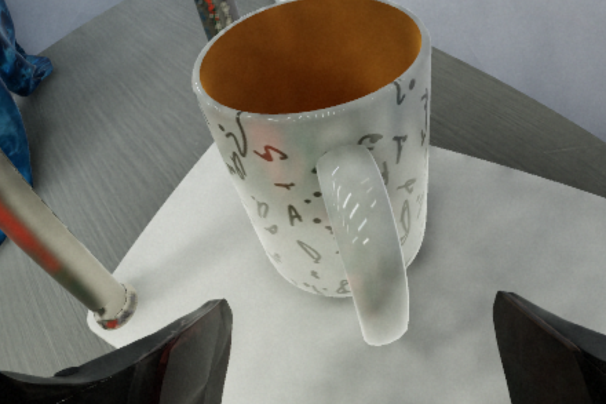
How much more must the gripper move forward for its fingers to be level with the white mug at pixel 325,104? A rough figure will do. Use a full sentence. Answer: The remaining forward travel before the fingers are even with the white mug at pixel 325,104 is 12 cm.
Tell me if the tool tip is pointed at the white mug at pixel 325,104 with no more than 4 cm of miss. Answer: Yes
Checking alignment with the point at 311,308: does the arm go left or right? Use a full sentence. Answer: To grasp the point at 311,308, the jaws have to slide left.
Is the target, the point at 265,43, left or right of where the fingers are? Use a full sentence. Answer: In the photo, the point at 265,43 is found to the left of the gripper.
